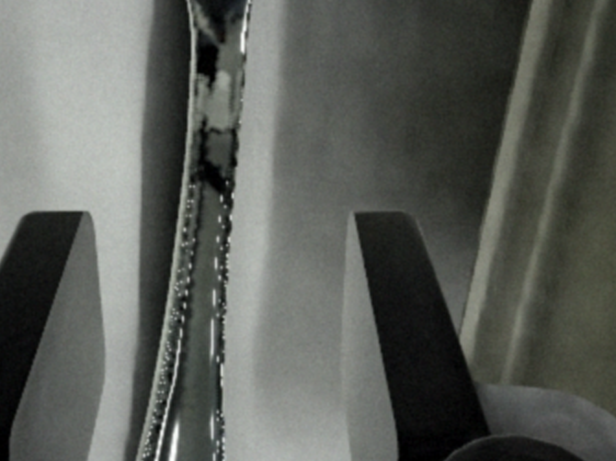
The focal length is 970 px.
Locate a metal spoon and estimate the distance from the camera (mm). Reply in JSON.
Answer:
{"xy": [193, 395], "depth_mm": 169}

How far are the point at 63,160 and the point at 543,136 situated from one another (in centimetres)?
6.9

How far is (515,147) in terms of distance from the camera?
5.02 inches

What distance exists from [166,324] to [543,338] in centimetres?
6.0

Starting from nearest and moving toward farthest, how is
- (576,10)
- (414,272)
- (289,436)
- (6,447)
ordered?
(6,447) < (414,272) < (576,10) < (289,436)

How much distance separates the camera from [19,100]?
0.451 feet

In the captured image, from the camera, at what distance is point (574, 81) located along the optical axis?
119 millimetres

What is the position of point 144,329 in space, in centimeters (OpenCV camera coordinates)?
(-2.8, 1.7, 16.5)

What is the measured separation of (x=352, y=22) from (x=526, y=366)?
5.7cm

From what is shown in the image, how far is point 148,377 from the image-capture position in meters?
0.171

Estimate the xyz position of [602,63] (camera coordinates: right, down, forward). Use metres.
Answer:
(0.035, -0.020, 0.118)

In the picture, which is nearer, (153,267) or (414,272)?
(414,272)

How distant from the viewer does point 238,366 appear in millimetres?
176

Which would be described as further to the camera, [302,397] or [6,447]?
[302,397]

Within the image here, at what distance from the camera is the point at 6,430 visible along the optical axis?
0.068 metres

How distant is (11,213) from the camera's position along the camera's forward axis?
5.77 inches

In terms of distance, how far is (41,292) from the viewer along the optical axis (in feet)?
0.274
